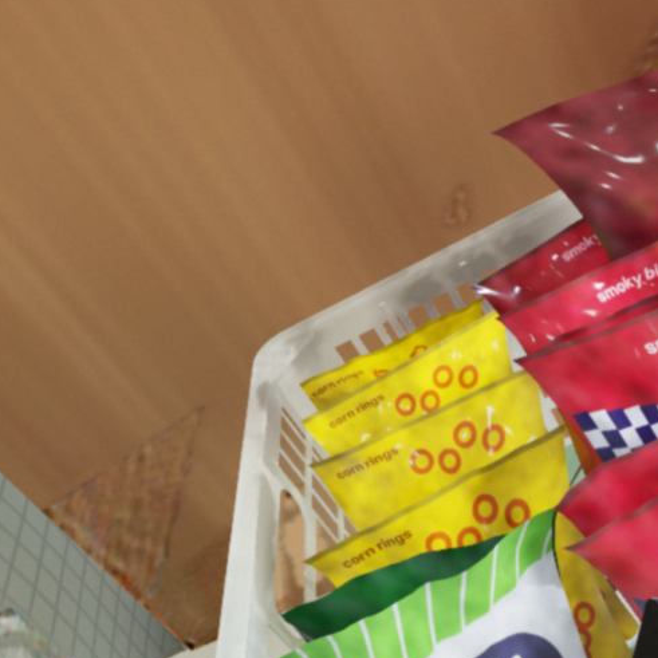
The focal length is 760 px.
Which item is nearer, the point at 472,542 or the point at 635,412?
the point at 635,412

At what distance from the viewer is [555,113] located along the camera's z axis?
0.409 m

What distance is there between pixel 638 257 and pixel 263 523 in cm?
23.2

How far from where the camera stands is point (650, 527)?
26.3 cm

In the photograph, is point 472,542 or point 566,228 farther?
point 566,228

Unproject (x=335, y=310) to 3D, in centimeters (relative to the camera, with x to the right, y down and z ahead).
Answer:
(0.5, -1.2, 48.5)

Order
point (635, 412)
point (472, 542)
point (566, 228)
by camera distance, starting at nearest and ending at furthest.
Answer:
1. point (635, 412)
2. point (472, 542)
3. point (566, 228)

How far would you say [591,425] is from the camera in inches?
13.27

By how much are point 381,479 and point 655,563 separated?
18.2 cm

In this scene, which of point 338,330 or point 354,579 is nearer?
point 354,579

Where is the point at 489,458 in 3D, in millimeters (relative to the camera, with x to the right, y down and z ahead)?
(86, 70, 401)

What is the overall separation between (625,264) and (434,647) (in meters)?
0.215

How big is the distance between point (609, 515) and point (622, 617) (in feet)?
0.503

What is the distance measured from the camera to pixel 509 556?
29.4cm

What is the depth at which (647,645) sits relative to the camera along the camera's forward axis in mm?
103

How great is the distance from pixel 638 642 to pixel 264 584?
0.260 metres

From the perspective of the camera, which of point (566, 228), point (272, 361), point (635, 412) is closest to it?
point (635, 412)

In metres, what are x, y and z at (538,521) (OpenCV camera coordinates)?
(0.082, 0.076, 0.292)

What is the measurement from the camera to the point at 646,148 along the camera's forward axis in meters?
0.394

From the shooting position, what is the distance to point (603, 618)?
36.4 centimetres

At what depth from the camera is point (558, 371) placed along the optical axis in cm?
33.7

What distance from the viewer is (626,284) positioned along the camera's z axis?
390 millimetres

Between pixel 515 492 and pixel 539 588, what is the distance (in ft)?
0.244
